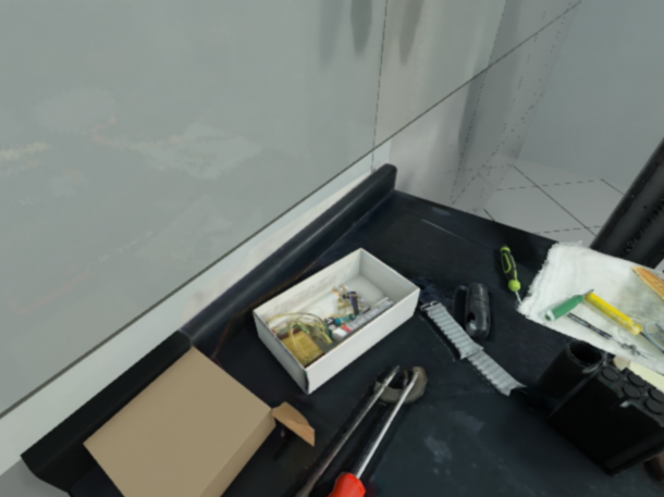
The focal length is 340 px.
**The black tool stand @ [586, 422] — depth? Answer in inches.**
about 11.2in

**The white cloth @ [570, 280] — depth? Answer in inches.**
about 18.3in

**The surface at [94, 349] — depth? Answer in inches.**
about 10.9in

**The brown cardboard box @ [164, 436] — depth? Answer in inches.**
about 10.6in

